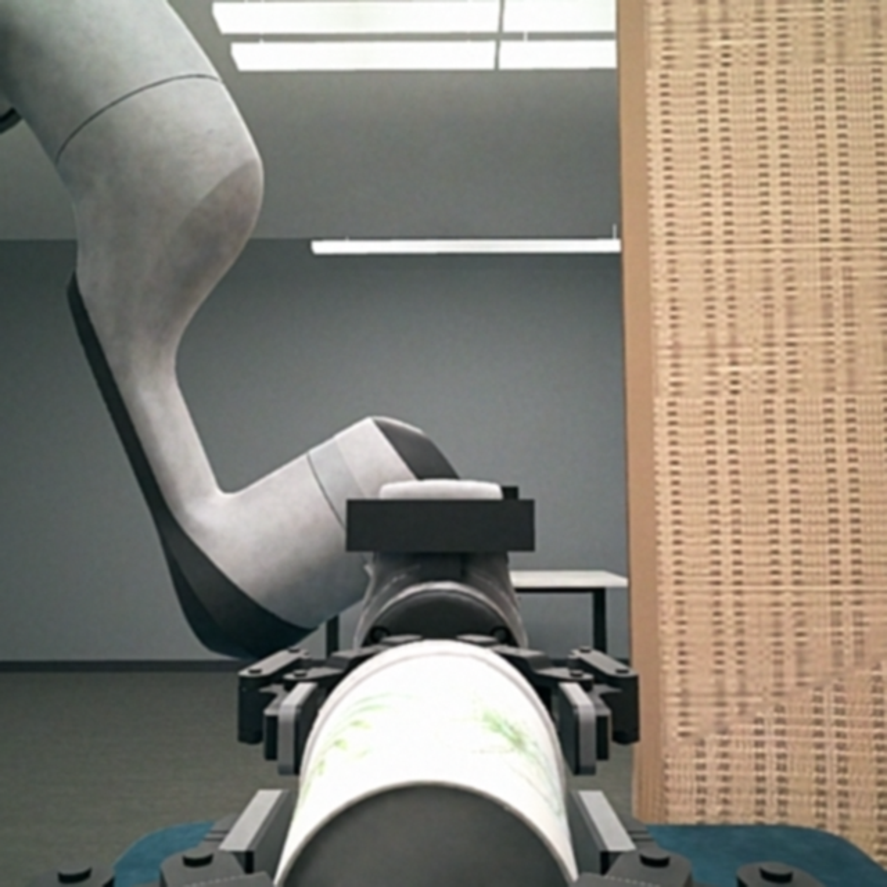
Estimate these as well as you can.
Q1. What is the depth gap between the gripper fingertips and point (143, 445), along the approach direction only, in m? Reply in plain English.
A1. Approximately 0.294 m.

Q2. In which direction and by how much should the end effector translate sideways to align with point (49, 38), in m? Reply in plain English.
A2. 0.205 m to the left, approximately.

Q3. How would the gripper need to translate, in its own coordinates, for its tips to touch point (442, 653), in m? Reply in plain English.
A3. 0.003 m to the right, 0.035 m up and 0.030 m forward to get there.

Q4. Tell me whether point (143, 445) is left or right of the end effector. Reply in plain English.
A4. Should be left.

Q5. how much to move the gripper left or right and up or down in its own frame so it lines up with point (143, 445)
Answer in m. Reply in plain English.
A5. Aligning the claw with point (143, 445) in the gripper's frame takes 0.169 m to the left and 0.111 m up.

